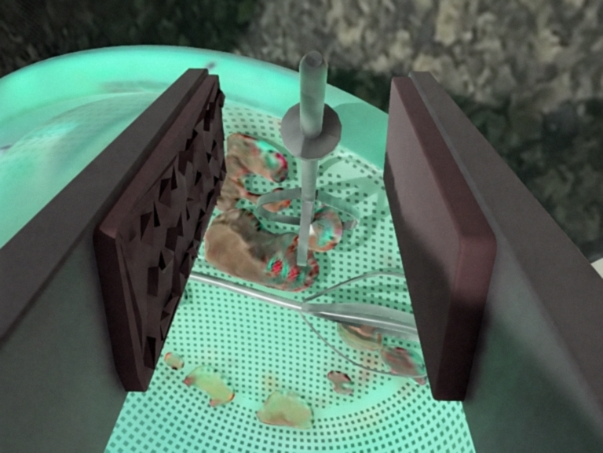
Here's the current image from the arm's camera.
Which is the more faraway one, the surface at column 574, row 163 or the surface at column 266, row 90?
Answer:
surface at column 574, row 163
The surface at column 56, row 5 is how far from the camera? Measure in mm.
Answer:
265
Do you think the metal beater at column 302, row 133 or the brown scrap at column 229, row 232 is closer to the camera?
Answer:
metal beater
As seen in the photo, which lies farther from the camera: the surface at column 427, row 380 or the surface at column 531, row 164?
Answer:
surface at column 427, row 380
